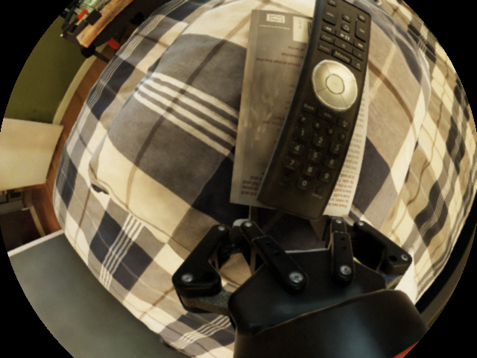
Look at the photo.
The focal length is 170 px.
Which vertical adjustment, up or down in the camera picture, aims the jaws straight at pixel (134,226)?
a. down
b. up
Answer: a
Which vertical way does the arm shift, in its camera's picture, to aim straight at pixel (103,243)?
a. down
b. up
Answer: a
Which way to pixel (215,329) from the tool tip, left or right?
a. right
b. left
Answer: b
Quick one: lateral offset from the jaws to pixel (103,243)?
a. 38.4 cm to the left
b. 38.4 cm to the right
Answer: a
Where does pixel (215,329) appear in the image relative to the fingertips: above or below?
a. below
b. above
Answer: a
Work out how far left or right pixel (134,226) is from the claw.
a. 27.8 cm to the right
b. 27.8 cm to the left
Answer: b
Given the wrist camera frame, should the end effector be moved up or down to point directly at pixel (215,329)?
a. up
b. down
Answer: b
